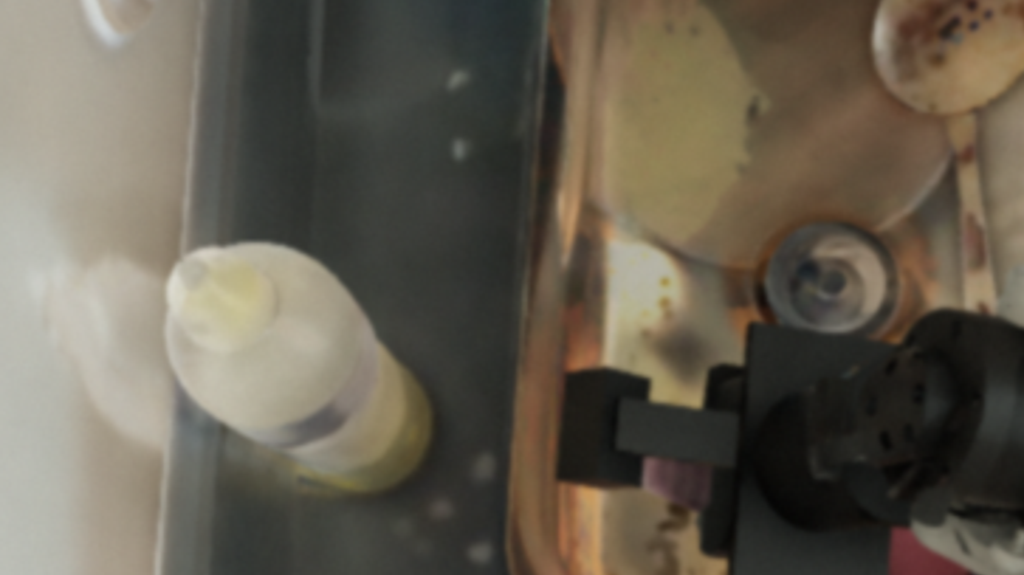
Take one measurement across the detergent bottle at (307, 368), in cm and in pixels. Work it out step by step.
Physical span ≈ 5.6 cm
Opposite edges: (242, 433), (363, 313)
Span in pixels = √((363 - 242)² + (433 - 313)²) = 170 px
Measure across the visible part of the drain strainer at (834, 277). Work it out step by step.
Physical span ≈ 6.7 cm
Opposite edges: (767, 267), (899, 287)
Span in pixels = √((899 - 767)² + (287 - 267)²) = 134 px
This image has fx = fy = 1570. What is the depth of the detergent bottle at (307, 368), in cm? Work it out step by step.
Distance from the camera = focal length × physical span / span in pixels = 1570 × 5.6 / 170 = 51.7 cm
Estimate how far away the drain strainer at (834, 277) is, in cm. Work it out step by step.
Distance from the camera = focal length × physical span / span in pixels = 1570 × 6.7 / 134 = 78.5 cm
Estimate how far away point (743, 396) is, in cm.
61.2
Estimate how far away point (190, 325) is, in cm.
45.5
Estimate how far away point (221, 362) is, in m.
0.479
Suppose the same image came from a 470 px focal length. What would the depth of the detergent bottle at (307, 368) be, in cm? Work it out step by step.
Distance from the camera = focal length × physical span / span in pixels = 470 × 5.6 / 170 = 15.5 cm
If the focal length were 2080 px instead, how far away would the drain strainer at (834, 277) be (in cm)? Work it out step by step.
Distance from the camera = focal length × physical span / span in pixels = 2080 × 6.7 / 134 = 104.0 cm
